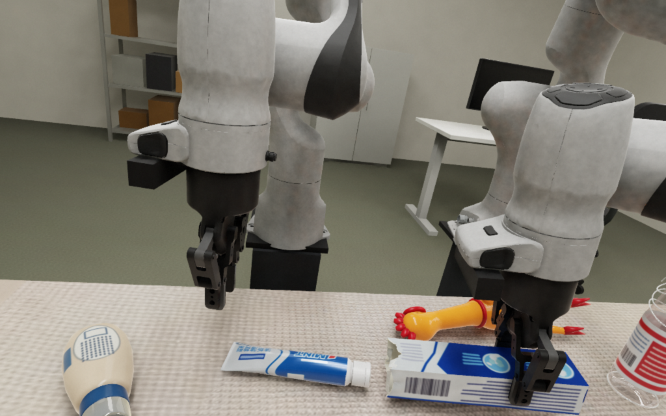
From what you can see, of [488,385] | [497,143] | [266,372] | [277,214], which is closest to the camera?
[488,385]

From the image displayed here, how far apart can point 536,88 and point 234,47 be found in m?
0.650

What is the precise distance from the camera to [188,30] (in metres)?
0.309

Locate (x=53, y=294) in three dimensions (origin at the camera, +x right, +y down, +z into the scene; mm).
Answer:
(-415, 128, 552)

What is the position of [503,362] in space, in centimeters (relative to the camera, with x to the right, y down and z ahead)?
(20.7, 18.7, 45.1)

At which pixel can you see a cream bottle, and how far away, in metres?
[92,347], 0.418 metres

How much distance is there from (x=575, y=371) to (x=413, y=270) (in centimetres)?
178.4

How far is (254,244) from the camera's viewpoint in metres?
0.759

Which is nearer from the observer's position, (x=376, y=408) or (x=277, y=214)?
(x=376, y=408)

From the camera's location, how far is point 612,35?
0.635 meters

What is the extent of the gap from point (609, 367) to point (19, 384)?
80.8cm

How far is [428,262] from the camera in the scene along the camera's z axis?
2321 millimetres

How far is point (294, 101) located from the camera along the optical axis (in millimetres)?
412

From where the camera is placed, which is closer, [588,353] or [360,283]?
[588,353]

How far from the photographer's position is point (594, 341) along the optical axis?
645 millimetres

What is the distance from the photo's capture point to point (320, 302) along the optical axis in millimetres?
630

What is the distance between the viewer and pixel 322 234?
32.18 inches

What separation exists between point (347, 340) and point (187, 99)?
39.9 centimetres

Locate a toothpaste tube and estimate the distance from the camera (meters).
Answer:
(243, 357), 0.476 meters
